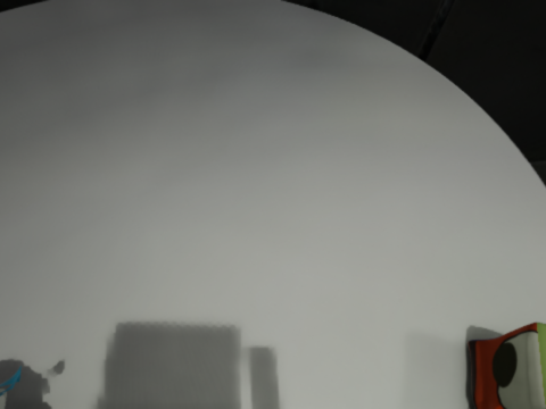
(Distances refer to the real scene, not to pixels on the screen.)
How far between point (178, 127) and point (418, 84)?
366 mm

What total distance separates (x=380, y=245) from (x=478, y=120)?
0.27 m

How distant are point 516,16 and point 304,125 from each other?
0.80 metres

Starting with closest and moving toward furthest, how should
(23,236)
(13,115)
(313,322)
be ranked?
(313,322) < (23,236) < (13,115)

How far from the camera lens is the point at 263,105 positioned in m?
0.50

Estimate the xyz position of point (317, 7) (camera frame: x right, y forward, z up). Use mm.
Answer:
(103, 832, 459)

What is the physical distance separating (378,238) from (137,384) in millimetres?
277

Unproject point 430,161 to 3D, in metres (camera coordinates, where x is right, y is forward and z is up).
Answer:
(0.200, 0.464, 0.055)

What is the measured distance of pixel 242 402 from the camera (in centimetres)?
29.7

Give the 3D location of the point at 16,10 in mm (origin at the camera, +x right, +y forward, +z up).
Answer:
(-451, 600, 341)

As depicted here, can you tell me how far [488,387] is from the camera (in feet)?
0.97

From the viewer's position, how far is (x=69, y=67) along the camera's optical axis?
523 mm

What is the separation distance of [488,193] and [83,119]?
0.52m

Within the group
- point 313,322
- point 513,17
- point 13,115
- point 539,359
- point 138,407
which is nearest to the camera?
point 539,359

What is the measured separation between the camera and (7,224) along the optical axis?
1.217 feet

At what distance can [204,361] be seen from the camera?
1.022 ft

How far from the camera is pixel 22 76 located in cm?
50.5

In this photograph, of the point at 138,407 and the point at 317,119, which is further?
the point at 317,119

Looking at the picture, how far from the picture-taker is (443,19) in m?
0.96

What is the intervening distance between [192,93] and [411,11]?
64.5 centimetres

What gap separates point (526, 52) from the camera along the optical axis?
3.344 ft

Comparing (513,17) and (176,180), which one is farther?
(513,17)

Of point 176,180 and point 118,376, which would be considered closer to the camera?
point 118,376
